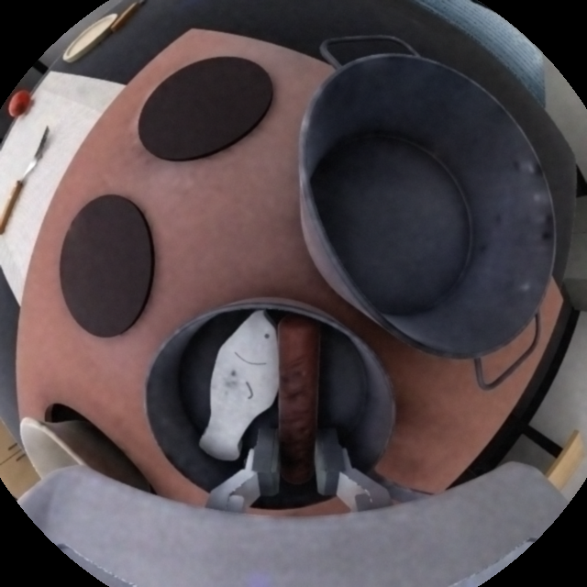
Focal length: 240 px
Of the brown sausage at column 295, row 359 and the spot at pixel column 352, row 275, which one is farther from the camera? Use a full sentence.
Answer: In this photo, of the spot at pixel column 352, row 275 and the brown sausage at column 295, row 359, the more distant one is the spot at pixel column 352, row 275.
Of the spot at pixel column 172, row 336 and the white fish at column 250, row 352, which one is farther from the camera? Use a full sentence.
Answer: In this photo, of the white fish at column 250, row 352 and the spot at pixel column 172, row 336, the more distant one is the white fish at column 250, row 352.
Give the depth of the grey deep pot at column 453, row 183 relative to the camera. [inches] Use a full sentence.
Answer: The estimated depth of the grey deep pot at column 453, row 183 from the camera is 4.6 inches.
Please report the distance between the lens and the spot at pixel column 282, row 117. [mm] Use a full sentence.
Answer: From where the picture was taken, the spot at pixel column 282, row 117 is about 121 millimetres away.
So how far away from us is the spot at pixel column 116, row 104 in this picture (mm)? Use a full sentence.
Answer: Along the camera's viewing axis, the spot at pixel column 116, row 104 is 116 millimetres out.
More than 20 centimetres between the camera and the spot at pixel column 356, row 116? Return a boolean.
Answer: False
